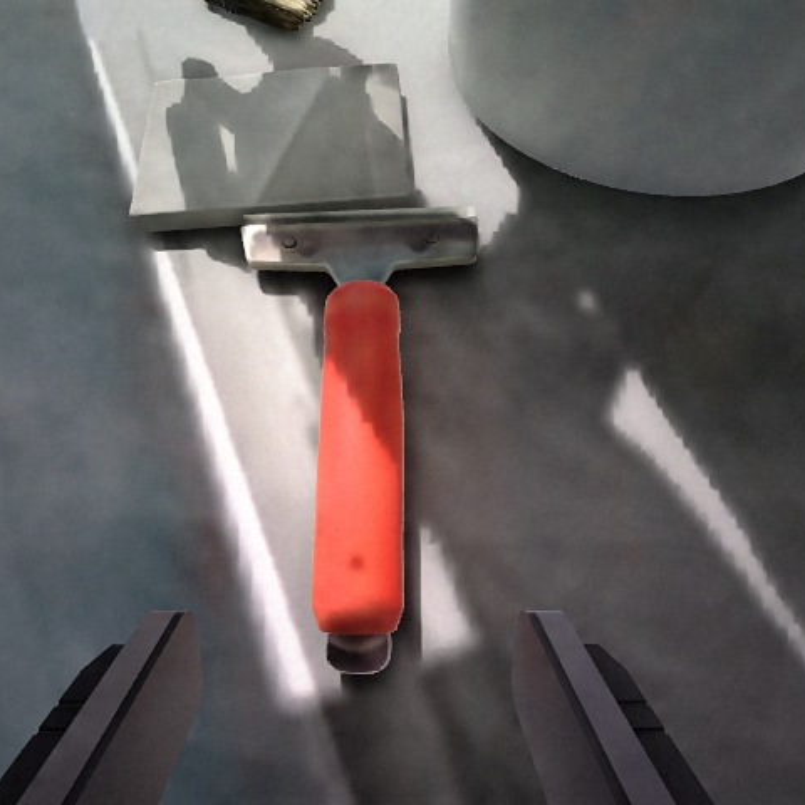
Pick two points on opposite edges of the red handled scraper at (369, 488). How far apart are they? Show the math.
True size ≈ 17.5 cm
Edges: (359, 209), (377, 672)
Size in the image = √((377 - 359)² + (672 - 209)²) = 463 px
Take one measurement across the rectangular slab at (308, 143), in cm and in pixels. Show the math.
True size ≈ 12.7 cm
Edges: (139, 158), (403, 135)
Size in the image = √((403 - 139)² + (158 - 135)²) = 265 px
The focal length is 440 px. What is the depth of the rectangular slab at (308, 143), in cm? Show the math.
Distance = focal length × true size / size in the image = 440 × 12.7 / 265 = 21.1 cm
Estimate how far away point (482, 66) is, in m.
0.200
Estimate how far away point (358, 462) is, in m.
0.142
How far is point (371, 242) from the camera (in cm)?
18.7
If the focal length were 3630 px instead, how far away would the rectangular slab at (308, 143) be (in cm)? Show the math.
Distance = focal length × true size / size in the image = 3630 × 12.7 / 265 = 174.0 cm
